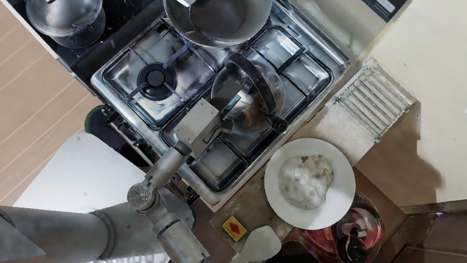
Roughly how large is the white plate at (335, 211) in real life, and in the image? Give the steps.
Real size ≈ 22.6 cm
Edge pixels: (263, 183), (355, 183)
Size in pixels = 355 - 263 = 92 px
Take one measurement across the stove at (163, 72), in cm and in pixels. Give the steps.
Real size ≈ 23.0 cm
Edge pixels: (133, 43), (191, 99)
Size in pixels = √((191 - 133)² + (99 - 43)²) = 81 px
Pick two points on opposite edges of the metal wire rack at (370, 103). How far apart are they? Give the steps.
Real size ≈ 14.3 cm
Edge pixels: (350, 84), (391, 123)
Size in pixels = √((391 - 350)² + (123 - 84)²) = 57 px
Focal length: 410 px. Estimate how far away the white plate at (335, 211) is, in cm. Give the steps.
Depth = focal length · real size / size in pixels = 410 · 22.6 / 92 = 100.7 cm
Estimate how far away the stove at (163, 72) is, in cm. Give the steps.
Depth = focal length · real size / size in pixels = 410 · 23.0 / 81 = 116.4 cm
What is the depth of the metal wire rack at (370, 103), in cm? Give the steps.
Depth = focal length · real size / size in pixels = 410 · 14.3 / 57 = 102.9 cm
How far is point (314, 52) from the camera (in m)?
1.176
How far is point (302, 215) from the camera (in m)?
1.008
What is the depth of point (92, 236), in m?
1.206
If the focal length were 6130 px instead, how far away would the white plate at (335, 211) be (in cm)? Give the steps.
Depth = focal length · real size / size in pixels = 6130 · 22.6 / 92 = 1505.8 cm
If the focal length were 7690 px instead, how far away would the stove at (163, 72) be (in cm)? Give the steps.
Depth = focal length · real size / size in pixels = 7690 · 23.0 / 81 = 2183.6 cm
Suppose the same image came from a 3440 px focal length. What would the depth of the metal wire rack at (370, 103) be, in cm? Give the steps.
Depth = focal length · real size / size in pixels = 3440 · 14.3 / 57 = 863.0 cm
